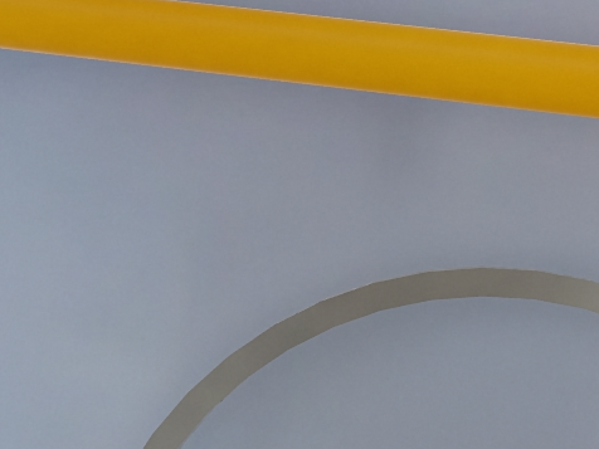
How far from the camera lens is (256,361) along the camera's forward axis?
0.440 feet

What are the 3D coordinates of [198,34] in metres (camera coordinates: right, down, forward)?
(-0.010, -0.018, 0.125)

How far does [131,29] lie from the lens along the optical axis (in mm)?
126

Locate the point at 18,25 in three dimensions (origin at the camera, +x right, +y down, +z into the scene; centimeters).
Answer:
(-2.7, -1.9, 12.7)

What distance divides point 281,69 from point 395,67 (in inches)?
0.45

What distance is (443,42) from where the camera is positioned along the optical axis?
0.402ft

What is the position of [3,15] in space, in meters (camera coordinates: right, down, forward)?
(-0.029, -0.020, 0.127)

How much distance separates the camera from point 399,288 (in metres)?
0.132

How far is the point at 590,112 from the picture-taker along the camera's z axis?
12.2cm

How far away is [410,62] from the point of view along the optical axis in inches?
4.82

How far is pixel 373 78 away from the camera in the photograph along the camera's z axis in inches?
4.88

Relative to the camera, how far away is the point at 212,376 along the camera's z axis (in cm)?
13.5

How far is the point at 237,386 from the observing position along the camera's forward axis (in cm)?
13.7
